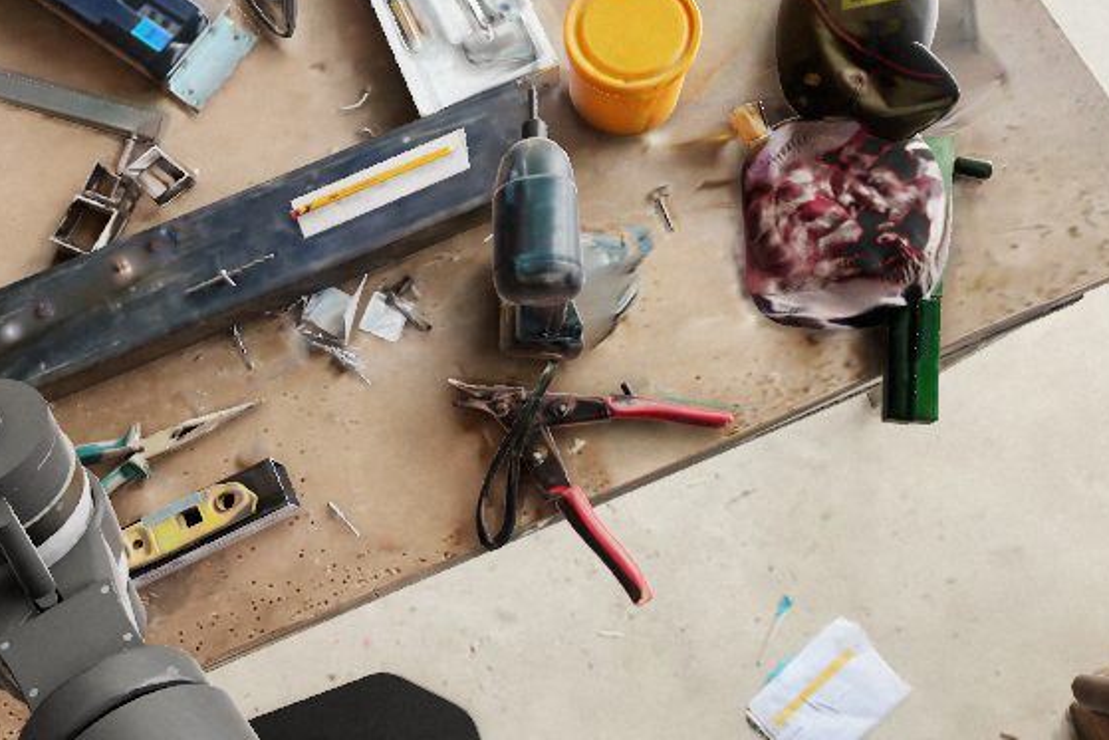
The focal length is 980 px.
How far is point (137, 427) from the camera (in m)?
0.897
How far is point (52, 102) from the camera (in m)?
1.000
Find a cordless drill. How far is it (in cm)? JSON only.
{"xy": [546, 258], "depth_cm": 66.6}
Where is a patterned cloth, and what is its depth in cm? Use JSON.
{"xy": [806, 262], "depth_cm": 89.1}
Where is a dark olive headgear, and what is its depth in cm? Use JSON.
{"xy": [844, 24], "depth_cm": 90.4}
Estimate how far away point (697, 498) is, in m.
1.730
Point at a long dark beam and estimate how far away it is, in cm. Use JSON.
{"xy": [42, 318], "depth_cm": 89.4}
